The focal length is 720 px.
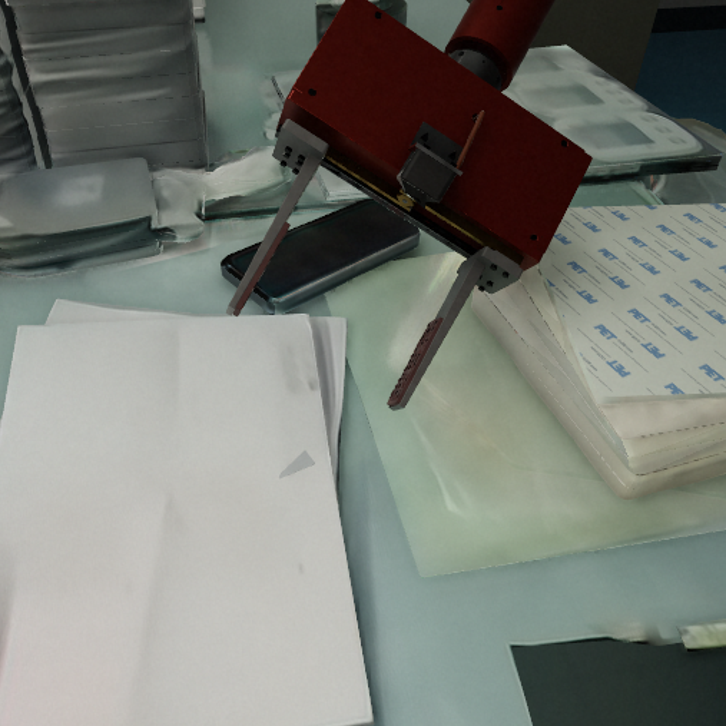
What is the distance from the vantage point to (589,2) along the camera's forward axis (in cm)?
199.6

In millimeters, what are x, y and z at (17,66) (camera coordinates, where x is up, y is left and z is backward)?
(261, 305, -648)

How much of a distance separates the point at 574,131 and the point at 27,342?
1.895ft

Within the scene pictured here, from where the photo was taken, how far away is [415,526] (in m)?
0.407

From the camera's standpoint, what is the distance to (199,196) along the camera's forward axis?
635mm

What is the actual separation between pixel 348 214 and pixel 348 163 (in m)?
0.231

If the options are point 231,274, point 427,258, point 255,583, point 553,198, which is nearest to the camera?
point 255,583

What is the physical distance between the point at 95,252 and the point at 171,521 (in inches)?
11.37

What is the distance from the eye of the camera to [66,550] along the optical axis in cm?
37.2

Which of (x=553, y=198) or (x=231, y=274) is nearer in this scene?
(x=553, y=198)

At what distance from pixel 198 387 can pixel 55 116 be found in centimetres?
33.1

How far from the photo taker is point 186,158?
692mm

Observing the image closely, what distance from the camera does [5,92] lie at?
2.020 feet

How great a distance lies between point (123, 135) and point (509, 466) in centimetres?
46.6

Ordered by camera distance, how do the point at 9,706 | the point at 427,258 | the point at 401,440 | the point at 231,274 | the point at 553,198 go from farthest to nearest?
the point at 427,258
the point at 231,274
the point at 401,440
the point at 553,198
the point at 9,706

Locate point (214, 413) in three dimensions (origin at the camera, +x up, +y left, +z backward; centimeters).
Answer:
(-3.2, 9.4, -45.1)

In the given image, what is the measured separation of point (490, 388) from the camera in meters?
0.494

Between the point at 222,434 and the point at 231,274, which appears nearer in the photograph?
the point at 222,434

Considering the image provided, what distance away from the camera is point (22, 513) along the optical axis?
1.276 feet

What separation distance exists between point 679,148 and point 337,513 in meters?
0.566

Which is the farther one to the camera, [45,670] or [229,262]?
[229,262]

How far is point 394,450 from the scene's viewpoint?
0.450 m

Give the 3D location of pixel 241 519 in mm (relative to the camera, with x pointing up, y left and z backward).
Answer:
(-86, 67, -392)
